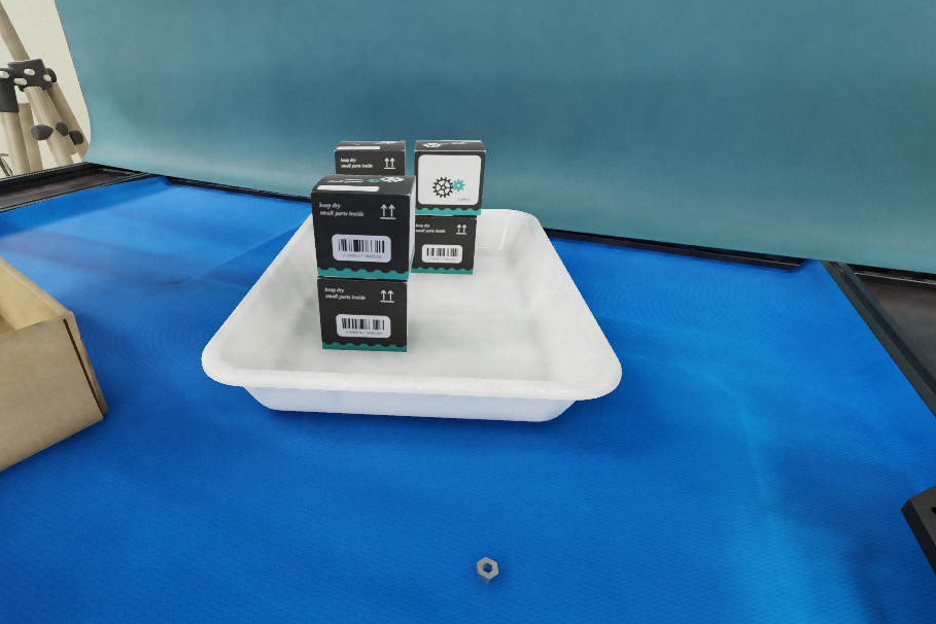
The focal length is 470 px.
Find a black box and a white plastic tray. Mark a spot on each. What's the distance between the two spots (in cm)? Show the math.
Black box: pixel (361, 241), depth ~ 28.5 cm
White plastic tray: pixel (482, 364), depth ~ 30.8 cm
Difference in the image plane ~ 10.9 cm
Depth difference = 30.8 - 28.5 = 2.3 cm
Straight-line distance = sqrt(difference in the image plane**2 + depth difference**2) = sqrt(10.9**2 + 2.3**2) = 11.1 cm
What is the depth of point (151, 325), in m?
0.361
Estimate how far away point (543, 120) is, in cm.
49.6
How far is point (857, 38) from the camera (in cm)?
37.3
